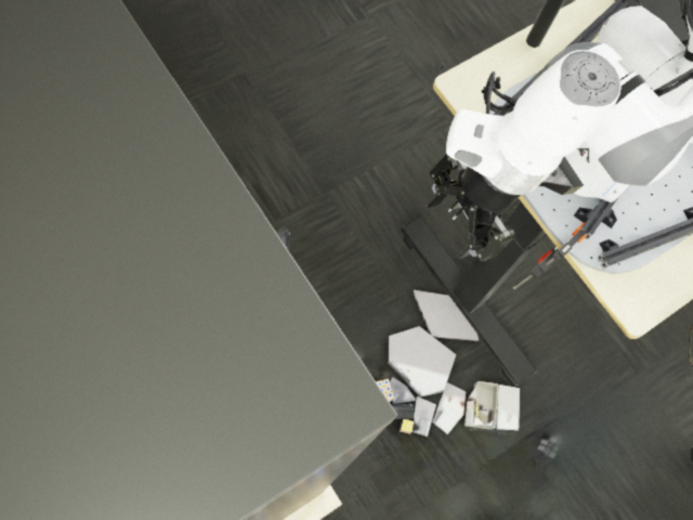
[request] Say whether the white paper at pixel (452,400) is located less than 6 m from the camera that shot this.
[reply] yes
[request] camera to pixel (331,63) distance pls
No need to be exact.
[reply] 2.8 m
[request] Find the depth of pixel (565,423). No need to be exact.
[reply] 2.4 m
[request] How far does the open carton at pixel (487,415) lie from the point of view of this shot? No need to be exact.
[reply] 2.4 m
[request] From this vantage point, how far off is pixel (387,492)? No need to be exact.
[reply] 2.3 m
